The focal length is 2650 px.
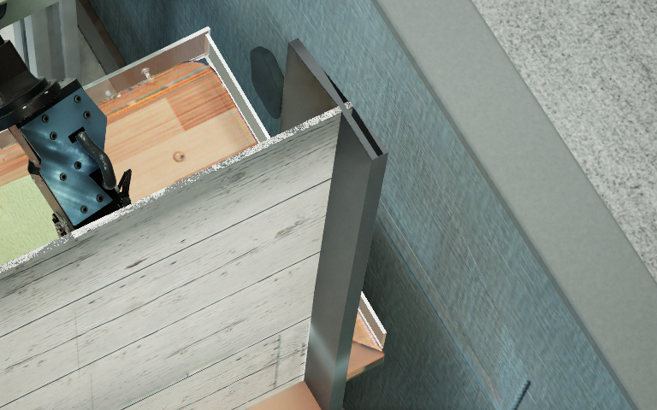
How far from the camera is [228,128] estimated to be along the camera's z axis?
1874 mm

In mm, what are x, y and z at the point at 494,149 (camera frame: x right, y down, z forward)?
(103, -35, 1646)

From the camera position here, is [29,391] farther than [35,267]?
Yes

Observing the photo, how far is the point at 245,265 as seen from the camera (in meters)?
1.549

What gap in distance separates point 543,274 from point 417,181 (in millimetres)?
178

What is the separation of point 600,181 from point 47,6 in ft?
2.342

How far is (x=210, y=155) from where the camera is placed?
1.864 m

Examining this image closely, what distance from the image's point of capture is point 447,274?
1.820m

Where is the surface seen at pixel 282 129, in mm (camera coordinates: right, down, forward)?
(-26, -44, 1532)

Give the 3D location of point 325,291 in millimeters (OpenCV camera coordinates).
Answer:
(-2, 53, 1627)

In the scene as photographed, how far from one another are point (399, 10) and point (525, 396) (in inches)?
11.26

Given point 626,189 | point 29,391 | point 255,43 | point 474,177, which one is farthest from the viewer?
point 626,189

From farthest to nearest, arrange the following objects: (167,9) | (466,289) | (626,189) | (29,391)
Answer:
1. (626,189)
2. (167,9)
3. (466,289)
4. (29,391)

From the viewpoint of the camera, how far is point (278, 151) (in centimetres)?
142.7

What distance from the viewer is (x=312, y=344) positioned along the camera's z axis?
1724mm

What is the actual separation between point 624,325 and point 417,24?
0.237 meters

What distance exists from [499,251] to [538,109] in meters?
0.100

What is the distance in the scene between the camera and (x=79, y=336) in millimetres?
1509

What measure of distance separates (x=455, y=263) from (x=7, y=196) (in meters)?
0.314

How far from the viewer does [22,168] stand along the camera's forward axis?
1.851m

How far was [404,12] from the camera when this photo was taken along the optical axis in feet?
5.520

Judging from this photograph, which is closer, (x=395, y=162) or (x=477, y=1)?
(x=395, y=162)

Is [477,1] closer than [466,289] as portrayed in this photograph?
No
